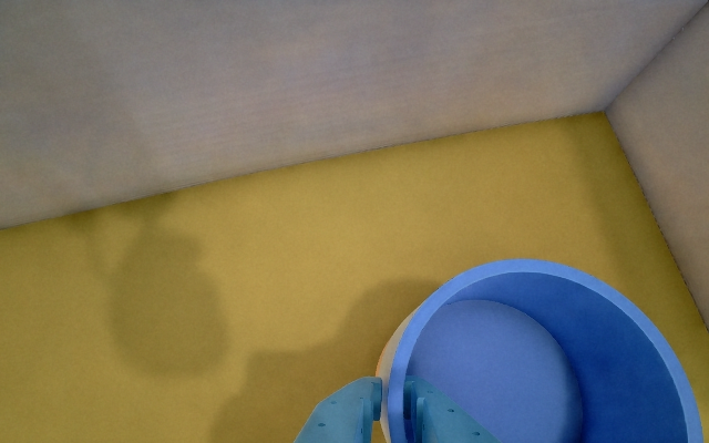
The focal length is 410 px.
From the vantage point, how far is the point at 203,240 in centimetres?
25.1

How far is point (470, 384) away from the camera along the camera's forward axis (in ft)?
0.509

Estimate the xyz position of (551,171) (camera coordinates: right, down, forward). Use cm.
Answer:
(12.8, -3.3, 26.6)

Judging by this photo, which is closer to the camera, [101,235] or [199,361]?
[199,361]

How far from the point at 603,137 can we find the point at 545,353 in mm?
182

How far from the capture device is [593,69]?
0.231 meters

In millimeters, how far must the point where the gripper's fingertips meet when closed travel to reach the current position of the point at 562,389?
86

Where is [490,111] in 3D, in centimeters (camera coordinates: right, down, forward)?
(8.4, -6.8, 25.3)

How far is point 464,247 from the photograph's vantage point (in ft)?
0.820

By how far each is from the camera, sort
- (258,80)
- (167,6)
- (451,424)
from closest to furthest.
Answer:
(451,424)
(167,6)
(258,80)

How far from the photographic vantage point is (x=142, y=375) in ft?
0.742

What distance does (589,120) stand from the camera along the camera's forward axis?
0.914 ft

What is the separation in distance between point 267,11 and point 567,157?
212 millimetres

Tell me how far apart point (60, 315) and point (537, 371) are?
9.94 inches

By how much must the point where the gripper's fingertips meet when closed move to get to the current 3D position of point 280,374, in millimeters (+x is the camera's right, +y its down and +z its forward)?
(-39, 35, 99)

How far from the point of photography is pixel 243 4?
0.480ft

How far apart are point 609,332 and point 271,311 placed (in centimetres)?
16.9

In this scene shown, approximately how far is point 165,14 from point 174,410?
0.632ft

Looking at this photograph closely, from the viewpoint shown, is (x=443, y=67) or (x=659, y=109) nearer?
(x=443, y=67)

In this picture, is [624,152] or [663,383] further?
[624,152]

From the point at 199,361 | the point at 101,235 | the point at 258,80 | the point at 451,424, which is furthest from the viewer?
the point at 101,235

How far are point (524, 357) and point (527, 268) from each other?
5.8 cm

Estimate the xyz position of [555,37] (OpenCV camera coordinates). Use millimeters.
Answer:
(98, -90, 199)

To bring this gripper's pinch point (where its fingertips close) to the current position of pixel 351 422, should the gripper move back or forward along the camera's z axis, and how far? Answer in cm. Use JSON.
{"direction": "back", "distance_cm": 3.3}

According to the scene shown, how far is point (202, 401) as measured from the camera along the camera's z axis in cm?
22.2

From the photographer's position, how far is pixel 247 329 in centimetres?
23.4

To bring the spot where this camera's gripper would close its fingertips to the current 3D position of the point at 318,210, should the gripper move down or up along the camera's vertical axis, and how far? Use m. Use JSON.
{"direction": "up", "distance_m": 0.056}
